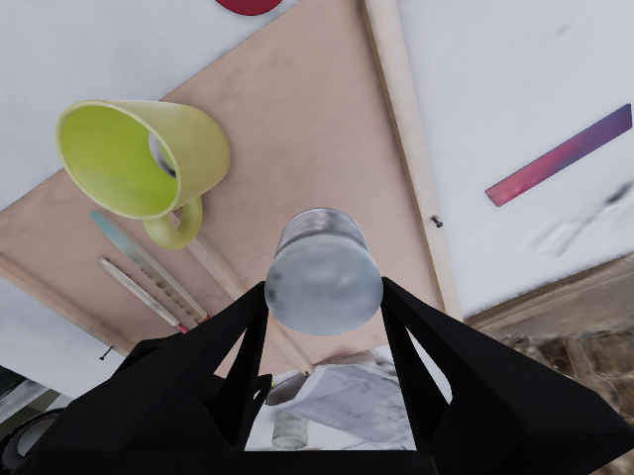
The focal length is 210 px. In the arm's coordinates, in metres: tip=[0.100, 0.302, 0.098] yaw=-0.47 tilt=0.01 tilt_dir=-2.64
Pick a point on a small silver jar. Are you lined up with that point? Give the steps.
Small silver jar: pixel (347, 227)
Spot straight below the gripper: (322, 244)
Error right in the picture ≈ 0.015 m
Error up in the picture ≈ 0.026 m
Picture right, in the arm's axes = (cos(yaw), sin(yaw)) = (cos(-0.47), sin(-0.47)) = (0.892, -0.453)
Picture up, in the arm's axes = (-sin(yaw), cos(yaw)) = (0.453, 0.892)
Move = error right · picture right + error up · picture up = 0.015 · (0.892, -0.453) + 0.026 · (0.453, 0.892) = (0.025, 0.016) m
Goal = tip + move = (0.100, 0.302) + (0.025, 0.016) = (0.125, 0.318) m
Distance to move = √(0.025² + 0.016²) = 0.030 m
Lined up (within 0.02 m)? 0.030 ≥ 0.02, so no
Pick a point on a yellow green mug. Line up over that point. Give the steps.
Yellow green mug: pixel (109, 156)
Spot straight below the gripper: (322, 244)
Error right in the picture ≈ -0.169 m
Error up in the picture ≈ 0.062 m
Picture right, in the arm's axes = (cos(yaw), sin(yaw)) = (cos(-0.47), sin(-0.47)) = (0.892, -0.453)
Picture up, in the arm's axes = (-sin(yaw), cos(yaw)) = (0.453, 0.892)
Move = error right · picture right + error up · picture up = -0.169 · (0.892, -0.453) + 0.062 · (0.453, 0.892) = (-0.123, 0.132) m
Goal = tip + move = (0.100, 0.302) + (-0.123, 0.132) = (-0.023, 0.434) m
Distance to move = √((-0.123)² + 0.132²) = 0.180 m
Lined up to begin with (within 0.02 m)? 0.180 ≥ 0.02, so no
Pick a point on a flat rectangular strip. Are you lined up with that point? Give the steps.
Flat rectangular strip: pixel (523, 184)
Spot straight below the gripper: (322, 244)
Error right in the picture ≈ 0.229 m
Error up in the picture ≈ 0.001 m
Picture right, in the arm's axes = (cos(yaw), sin(yaw)) = (cos(-0.47), sin(-0.47)) = (0.892, -0.453)
Picture up, in the arm's axes = (-sin(yaw), cos(yaw)) = (0.453, 0.892)
Move = error right · picture right + error up · picture up = 0.229 · (0.892, -0.453) + 0.001 · (0.453, 0.892) = (0.205, -0.103) m
Goal = tip + move = (0.100, 0.302) + (0.205, -0.103) = (0.305, 0.199) m
Distance to move = √(0.205² + (-0.103)²) = 0.229 m
Lined up (within 0.02 m)? 0.229 ≥ 0.02, so no
